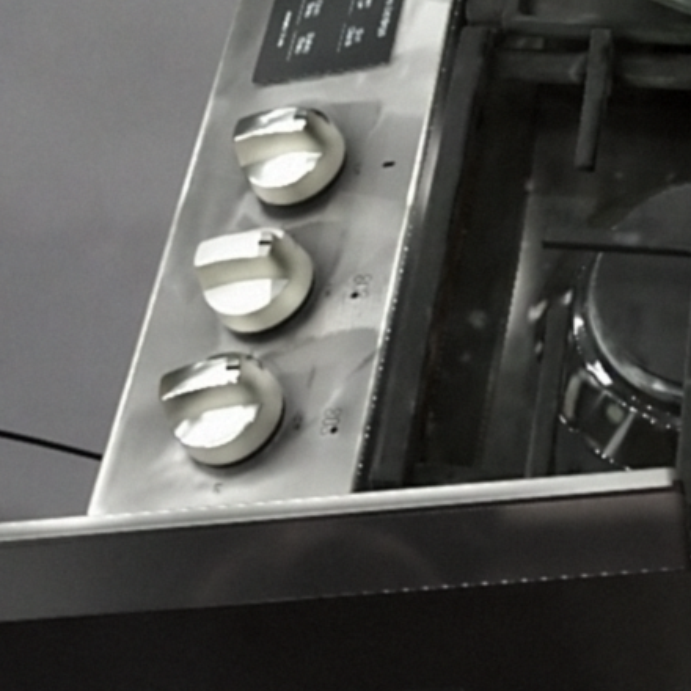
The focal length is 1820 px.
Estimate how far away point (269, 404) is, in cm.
78.6
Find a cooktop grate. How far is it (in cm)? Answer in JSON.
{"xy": [515, 66], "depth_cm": 88.6}
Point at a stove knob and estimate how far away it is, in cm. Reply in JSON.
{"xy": [244, 264], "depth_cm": 81.8}
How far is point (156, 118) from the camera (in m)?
2.140
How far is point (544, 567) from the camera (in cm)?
47.6
